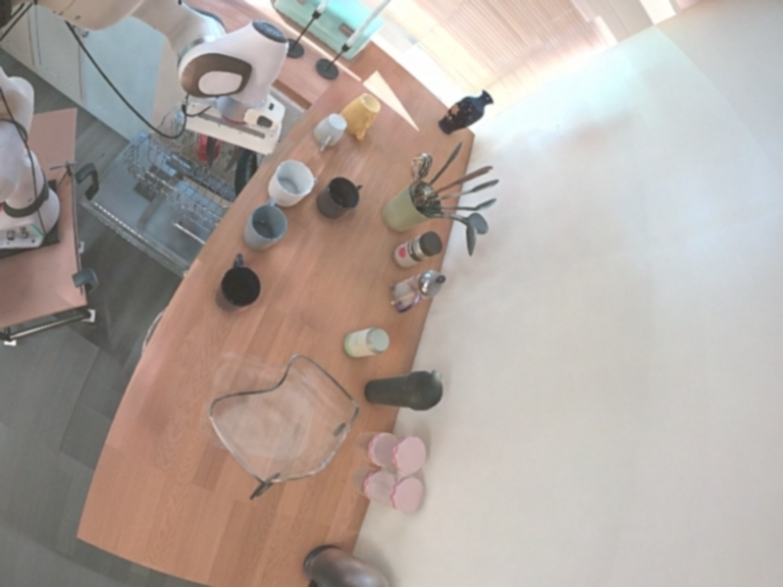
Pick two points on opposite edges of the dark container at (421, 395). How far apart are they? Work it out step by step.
True size ≈ 7.5 cm
Opposite edges: (403, 375), (403, 407)
Size in pixels = 407 − 375 = 32 px
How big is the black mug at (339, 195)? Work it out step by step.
True size ≈ 12.1 cm
Opposite edges: (321, 214), (353, 183)
Size in pixels = √((353 − 321)² + (214 − 183)²) = 45 px
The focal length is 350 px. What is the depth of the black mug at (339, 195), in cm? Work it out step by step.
Depth = focal length × true size ÷ size in pixels = 350 × 12.1 ÷ 45 = 94.1 cm
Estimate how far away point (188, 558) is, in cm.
52.0
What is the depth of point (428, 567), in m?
0.581
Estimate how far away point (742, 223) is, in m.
0.416
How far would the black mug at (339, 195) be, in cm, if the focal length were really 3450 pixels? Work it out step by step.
Depth = focal length × true size ÷ size in pixels = 3450 × 12.1 ÷ 45 = 927.7 cm
